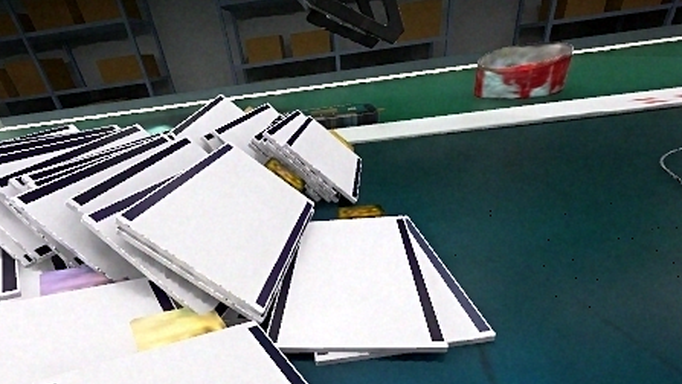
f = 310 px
For the white rectangular panel located at (x=229, y=200) and the spot at (x=347, y=128), whose distance to the camera is larger?

spot at (x=347, y=128)

Need depth of the spot at (x=412, y=305) from the camera. I need it in mm. Digits only.

83

Determine whether the spot at (x=470, y=307) is located at a distance greater than 60 mm from the camera. Write 1 for yes and 0 for no.

1

What's the 3D distance the white rectangular panel located at (x=229, y=200) to the spot at (x=347, y=128)? I need it in mm. Digits only.

206

